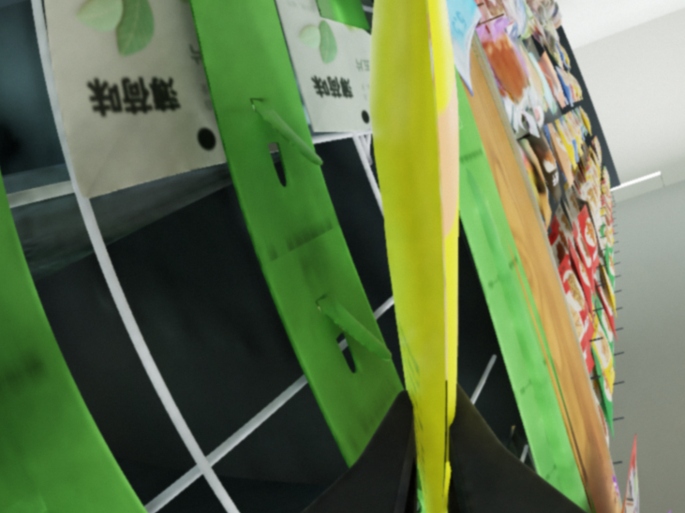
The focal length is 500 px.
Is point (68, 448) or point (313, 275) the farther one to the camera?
point (313, 275)

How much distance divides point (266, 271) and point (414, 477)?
6.4 cm

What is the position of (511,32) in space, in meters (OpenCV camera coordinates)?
(0.503, -0.674, 1.324)

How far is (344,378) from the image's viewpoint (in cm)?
15.0

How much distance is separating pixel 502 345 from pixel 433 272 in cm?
18.5

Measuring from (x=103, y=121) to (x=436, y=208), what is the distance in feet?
0.274

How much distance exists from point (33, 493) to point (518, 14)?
5.343 ft

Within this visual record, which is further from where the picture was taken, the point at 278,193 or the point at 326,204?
the point at 326,204

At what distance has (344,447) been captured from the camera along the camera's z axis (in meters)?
0.140

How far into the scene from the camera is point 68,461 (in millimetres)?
76

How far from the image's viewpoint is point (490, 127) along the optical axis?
0.287 meters

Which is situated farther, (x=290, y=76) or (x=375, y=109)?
(x=290, y=76)

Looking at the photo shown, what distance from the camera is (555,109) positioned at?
1.568 metres

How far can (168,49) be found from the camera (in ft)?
0.404

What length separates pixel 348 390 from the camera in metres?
0.150

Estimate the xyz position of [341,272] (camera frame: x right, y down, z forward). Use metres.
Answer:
(0.000, 0.005, 0.163)

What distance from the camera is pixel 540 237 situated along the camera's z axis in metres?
0.321
